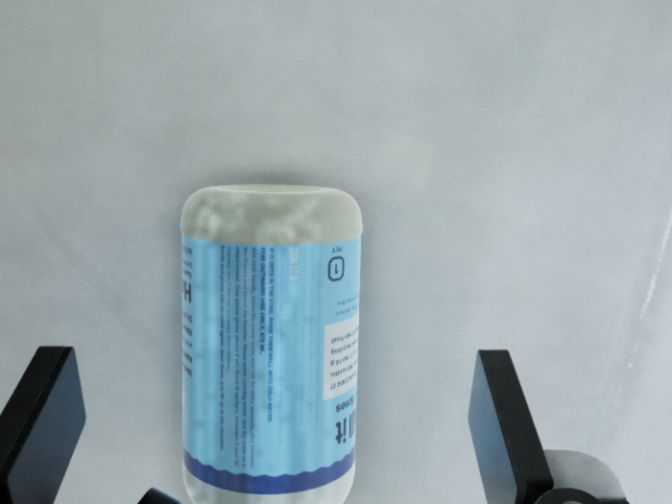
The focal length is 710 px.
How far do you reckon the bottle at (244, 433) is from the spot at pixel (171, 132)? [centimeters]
12.4 cm
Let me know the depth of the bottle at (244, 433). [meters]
0.241 m
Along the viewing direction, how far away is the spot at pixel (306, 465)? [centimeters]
24.7 cm
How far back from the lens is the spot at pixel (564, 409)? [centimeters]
31.8 cm
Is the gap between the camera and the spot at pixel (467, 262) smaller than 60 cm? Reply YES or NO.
YES
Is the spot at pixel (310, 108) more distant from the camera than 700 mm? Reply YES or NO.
NO
